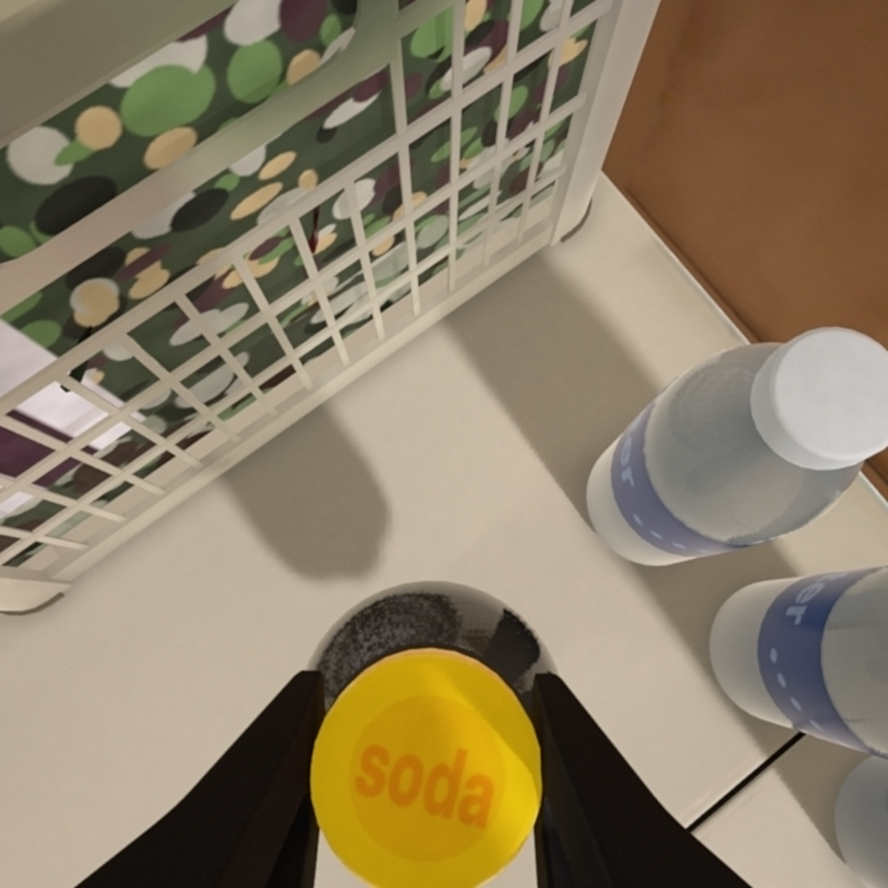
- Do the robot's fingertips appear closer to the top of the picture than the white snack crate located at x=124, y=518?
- No.
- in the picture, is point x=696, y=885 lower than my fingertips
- Yes.
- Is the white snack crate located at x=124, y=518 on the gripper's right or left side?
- Left, judging by the image.
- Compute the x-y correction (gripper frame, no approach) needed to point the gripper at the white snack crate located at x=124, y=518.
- You'd move 11.9 cm left and 8.7 cm down.
